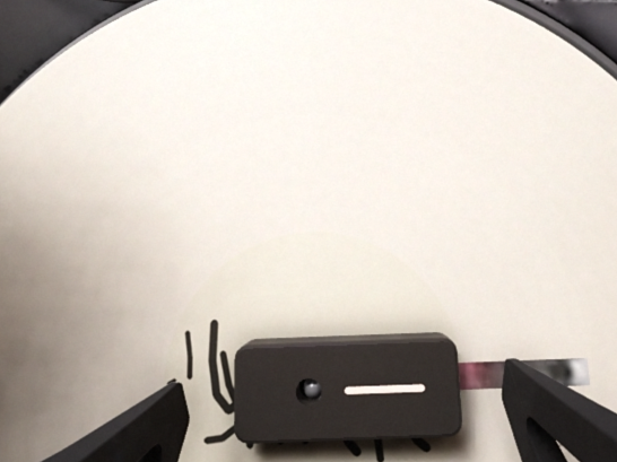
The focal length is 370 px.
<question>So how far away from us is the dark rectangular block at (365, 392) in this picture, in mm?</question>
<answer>112 mm</answer>
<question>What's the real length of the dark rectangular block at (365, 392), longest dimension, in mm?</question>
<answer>68 mm</answer>
